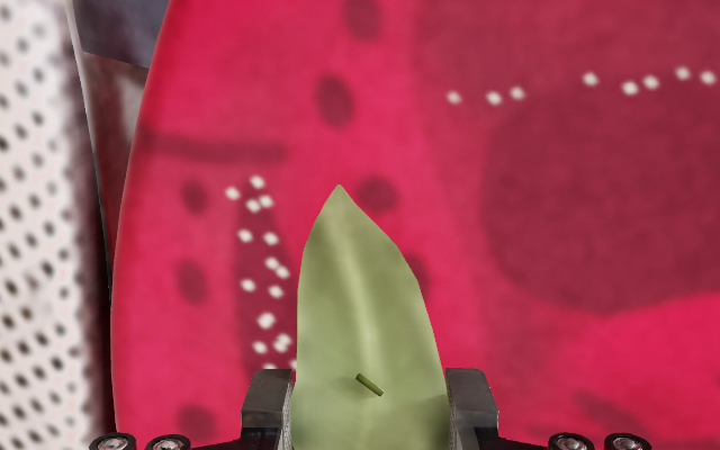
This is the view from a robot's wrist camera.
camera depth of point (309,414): 139 mm.
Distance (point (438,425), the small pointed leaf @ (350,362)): 21 mm.
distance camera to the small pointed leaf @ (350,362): 136 mm.
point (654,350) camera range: 181 mm.
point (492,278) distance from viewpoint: 181 mm.
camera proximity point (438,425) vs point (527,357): Point (438,425).
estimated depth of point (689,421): 186 mm.
